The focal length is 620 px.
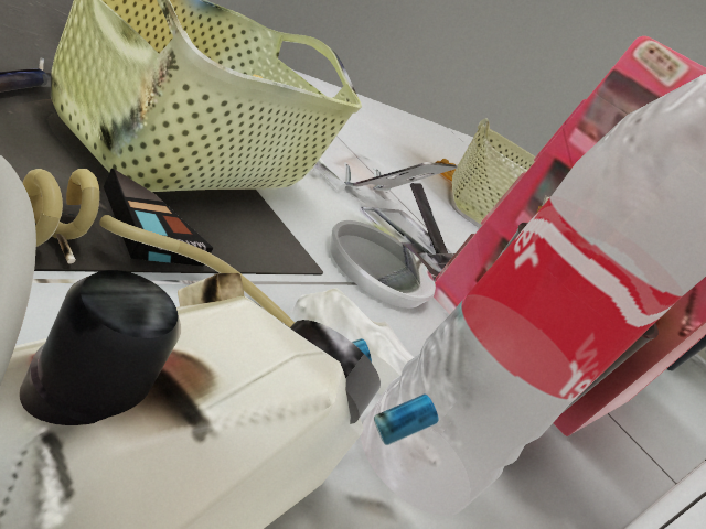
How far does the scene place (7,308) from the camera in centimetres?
12.2

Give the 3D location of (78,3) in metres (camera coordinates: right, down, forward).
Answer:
(-0.142, -0.135, 0.319)

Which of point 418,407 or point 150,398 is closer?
point 150,398

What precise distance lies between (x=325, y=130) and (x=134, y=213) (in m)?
0.148

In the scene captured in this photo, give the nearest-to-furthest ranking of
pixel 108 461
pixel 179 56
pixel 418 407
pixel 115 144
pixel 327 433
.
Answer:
pixel 108 461 → pixel 327 433 → pixel 418 407 → pixel 179 56 → pixel 115 144

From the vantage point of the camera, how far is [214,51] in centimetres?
44.0

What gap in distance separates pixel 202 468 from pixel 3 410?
1.66 inches

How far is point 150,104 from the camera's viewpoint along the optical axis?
301mm

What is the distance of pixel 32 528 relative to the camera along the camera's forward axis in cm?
11.1

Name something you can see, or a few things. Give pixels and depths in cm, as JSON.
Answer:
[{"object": "tan coiled hose", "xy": [49, 224], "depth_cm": 24.6}, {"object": "metal stand", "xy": [386, 184], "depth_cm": 54.2}, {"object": "grey round dish", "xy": [373, 256], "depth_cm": 43.8}]

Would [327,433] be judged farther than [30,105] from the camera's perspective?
No

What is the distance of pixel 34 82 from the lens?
36.1 centimetres

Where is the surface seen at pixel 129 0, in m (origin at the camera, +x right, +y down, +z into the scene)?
(-0.133, -0.157, 0.365)

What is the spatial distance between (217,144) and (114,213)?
0.064 metres

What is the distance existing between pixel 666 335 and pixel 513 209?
0.386 feet

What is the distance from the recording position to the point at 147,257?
0.292 metres

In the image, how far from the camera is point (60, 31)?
1.513ft

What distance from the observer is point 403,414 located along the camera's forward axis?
8.14 inches
